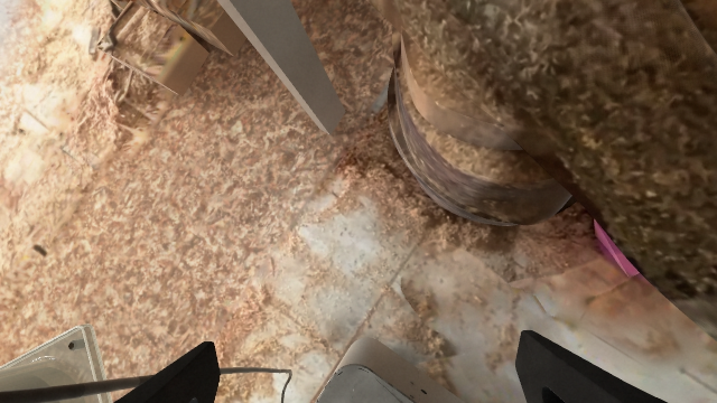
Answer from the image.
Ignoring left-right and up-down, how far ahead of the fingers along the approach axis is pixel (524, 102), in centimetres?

26.8 centimetres.

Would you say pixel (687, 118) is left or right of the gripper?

Right.

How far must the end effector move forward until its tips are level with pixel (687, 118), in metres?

0.195 metres.

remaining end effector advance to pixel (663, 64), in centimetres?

20.8 centimetres.

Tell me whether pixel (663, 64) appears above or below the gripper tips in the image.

Above.

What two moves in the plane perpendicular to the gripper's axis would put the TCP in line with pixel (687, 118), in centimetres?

Right 25.3 centimetres, up 3.8 centimetres.

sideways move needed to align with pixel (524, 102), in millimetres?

Right 159 millimetres.

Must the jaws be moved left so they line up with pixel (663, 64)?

No.

